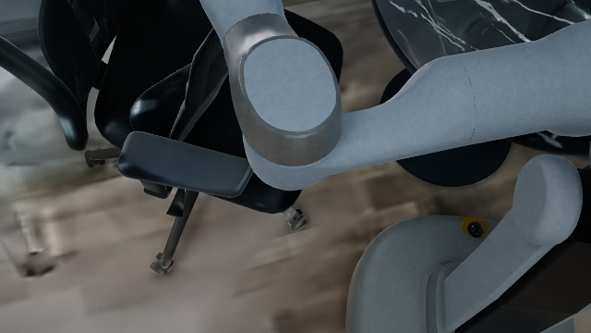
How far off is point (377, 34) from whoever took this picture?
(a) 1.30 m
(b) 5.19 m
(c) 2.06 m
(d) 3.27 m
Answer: (c) 2.06 m
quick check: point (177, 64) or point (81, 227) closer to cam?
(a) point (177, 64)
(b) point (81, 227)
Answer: (a) point (177, 64)
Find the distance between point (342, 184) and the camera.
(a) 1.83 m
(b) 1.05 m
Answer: (a) 1.83 m
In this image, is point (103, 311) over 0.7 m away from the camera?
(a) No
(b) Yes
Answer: (b) Yes
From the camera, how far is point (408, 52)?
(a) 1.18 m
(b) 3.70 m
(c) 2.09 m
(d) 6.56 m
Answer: (a) 1.18 m
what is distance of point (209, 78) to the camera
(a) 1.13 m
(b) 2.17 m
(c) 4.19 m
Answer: (a) 1.13 m
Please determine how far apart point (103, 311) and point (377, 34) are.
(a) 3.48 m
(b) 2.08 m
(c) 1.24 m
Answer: (c) 1.24 m
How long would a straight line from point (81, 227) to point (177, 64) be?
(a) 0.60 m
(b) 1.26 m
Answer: (a) 0.60 m
